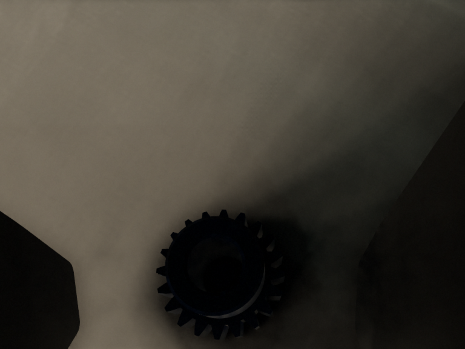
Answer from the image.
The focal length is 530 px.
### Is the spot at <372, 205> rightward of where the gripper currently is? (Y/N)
Y

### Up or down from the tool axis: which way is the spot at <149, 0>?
up

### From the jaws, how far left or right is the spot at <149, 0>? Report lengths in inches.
left: 0.7 in

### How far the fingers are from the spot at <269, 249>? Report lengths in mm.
~16 mm

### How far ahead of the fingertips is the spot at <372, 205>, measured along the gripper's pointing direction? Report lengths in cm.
~2.4 cm

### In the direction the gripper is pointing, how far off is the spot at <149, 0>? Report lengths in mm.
~51 mm

